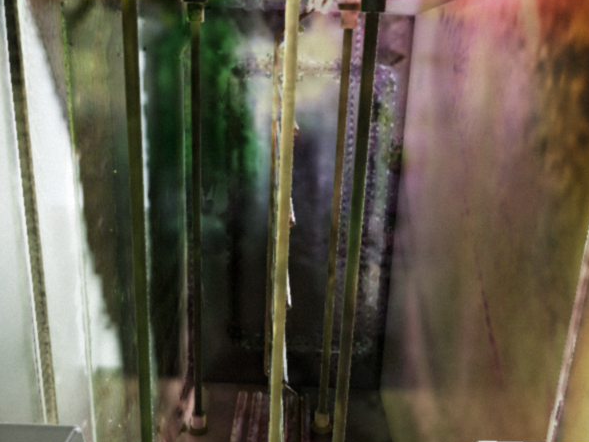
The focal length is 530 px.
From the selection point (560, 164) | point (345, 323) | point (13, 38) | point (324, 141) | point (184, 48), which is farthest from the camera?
point (324, 141)

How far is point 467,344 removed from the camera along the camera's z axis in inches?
9.92

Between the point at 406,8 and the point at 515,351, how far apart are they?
23.9cm

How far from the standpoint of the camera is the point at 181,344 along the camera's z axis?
1.337 feet

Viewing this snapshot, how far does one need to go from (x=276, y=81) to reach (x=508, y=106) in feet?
0.674

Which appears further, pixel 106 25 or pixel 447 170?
pixel 447 170

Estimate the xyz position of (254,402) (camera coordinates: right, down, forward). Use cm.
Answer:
(-3.4, 15.5, 45.3)

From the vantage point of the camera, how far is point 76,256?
187 mm

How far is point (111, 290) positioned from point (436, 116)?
211 mm

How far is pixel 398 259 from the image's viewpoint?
1.375 feet

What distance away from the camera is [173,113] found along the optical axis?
0.345 m

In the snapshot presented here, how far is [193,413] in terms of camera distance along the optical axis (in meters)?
0.416

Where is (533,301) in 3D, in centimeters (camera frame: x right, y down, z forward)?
(8.4, 2.8, 18.6)

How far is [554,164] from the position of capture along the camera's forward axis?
0.572ft

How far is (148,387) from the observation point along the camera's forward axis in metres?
0.252

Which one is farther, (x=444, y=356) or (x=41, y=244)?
(x=444, y=356)

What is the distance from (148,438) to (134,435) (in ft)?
0.121

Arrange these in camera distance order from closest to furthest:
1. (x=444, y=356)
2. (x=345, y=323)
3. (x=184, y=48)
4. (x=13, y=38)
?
(x=13, y=38) < (x=345, y=323) < (x=444, y=356) < (x=184, y=48)

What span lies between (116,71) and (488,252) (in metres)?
0.183

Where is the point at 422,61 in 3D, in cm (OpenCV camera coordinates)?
(8.8, -11.0, 36.2)

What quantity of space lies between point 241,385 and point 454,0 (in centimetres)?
35.8

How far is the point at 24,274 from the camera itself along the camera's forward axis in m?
0.154

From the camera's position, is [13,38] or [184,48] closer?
[13,38]
